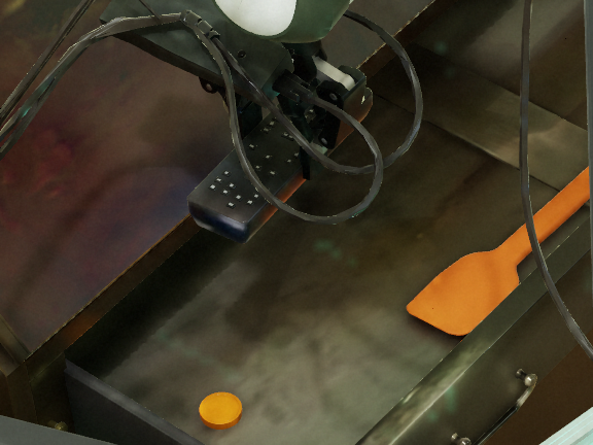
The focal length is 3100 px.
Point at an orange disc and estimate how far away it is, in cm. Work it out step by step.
Pixel: (227, 411)
Endpoints: (199, 411), (241, 411)
Span in the image = 241 - 199 = 42 px
Physical span ≈ 3.1 cm
Depth = focal length * physical span / span in the image = 3100 * 3.1 / 42 = 228.8 cm
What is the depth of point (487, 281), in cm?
236.2
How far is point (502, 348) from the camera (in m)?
2.235
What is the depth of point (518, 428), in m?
2.873
